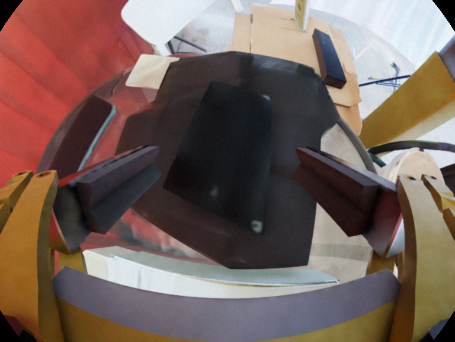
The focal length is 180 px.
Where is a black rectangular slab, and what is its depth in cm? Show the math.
Location: (239, 180)
Edges: (186, 131), (269, 167)
Size in pixels = √((269 - 186)² + (167 - 131)²) = 90 px
True size ≈ 7.2 cm
Distance from the camera = focal length × true size / size in pixels = 180 × 7.2 / 90 = 14.4 cm
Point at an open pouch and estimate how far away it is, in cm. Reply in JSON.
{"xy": [301, 14], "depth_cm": 35.9}
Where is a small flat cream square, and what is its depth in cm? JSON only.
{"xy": [150, 68], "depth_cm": 22.2}
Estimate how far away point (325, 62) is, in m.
0.323
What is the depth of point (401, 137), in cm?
46.2
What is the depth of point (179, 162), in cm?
13.8
